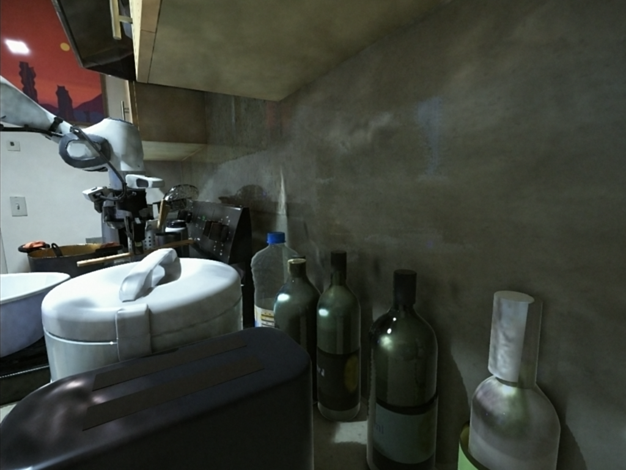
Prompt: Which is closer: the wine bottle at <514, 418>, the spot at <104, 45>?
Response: the wine bottle at <514, 418>

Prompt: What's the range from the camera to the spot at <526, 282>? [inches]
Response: approximately 11.7 inches

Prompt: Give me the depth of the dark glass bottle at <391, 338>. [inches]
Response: approximately 14.2 inches

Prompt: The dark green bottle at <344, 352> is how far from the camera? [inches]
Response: approximately 18.8 inches

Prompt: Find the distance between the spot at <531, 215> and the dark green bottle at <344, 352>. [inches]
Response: approximately 12.5 inches

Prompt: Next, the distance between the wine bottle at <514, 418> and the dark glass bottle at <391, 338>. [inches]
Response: approximately 5.1 inches

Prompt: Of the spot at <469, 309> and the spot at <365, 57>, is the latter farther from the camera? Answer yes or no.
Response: yes

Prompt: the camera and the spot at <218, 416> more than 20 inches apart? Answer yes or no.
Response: no

